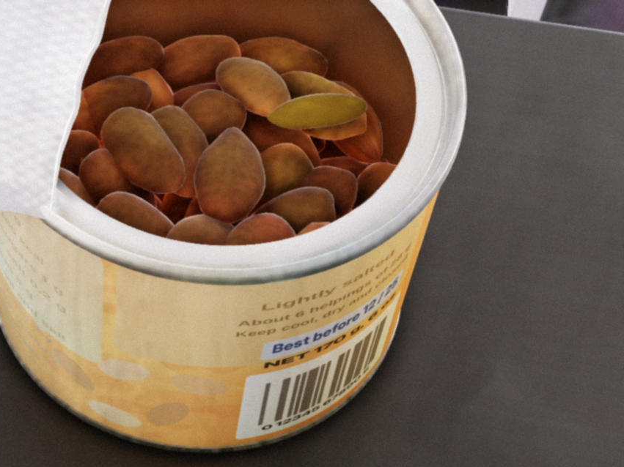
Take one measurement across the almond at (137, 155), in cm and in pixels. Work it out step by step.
Real size ≈ 1.1 cm
Endpoints: (119, 169), (167, 135)
Size in the image = √((167 − 119)² + (169 − 135)²) = 59 px
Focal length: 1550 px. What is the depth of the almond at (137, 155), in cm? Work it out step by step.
Depth = focal length × real size ÷ size in the image = 1550 × 1.1 ÷ 59 = 28.9 cm
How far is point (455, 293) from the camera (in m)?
0.316
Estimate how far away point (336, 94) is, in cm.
28.7
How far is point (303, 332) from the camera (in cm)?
26.3
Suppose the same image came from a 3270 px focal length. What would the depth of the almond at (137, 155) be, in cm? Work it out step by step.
Depth = focal length × real size ÷ size in the image = 3270 × 1.1 ÷ 59 = 61.0 cm
